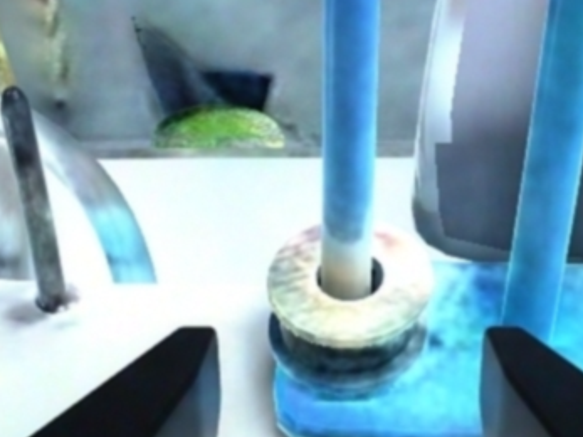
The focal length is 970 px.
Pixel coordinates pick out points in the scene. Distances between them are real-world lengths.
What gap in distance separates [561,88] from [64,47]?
2.417 ft

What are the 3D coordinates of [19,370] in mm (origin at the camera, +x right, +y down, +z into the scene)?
(-40, 23, 146)

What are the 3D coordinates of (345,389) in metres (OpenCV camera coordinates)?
(0.007, 0.023, 0.130)

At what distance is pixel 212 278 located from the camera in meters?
0.464

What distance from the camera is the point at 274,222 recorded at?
493mm

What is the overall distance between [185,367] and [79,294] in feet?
0.217

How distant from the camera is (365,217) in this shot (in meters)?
0.124

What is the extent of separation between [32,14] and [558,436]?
2.516 ft

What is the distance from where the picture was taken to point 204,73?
800 mm

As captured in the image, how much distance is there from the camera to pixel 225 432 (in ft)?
0.442

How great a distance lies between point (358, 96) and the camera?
11.3 cm

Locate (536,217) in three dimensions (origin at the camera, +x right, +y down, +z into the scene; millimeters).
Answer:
(30, 0, 119)

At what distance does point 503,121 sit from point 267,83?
0.698m

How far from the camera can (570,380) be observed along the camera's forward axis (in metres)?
0.091

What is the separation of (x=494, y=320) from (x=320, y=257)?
0.091 feet

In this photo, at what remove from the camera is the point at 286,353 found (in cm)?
13.4

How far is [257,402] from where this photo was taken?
0.455ft
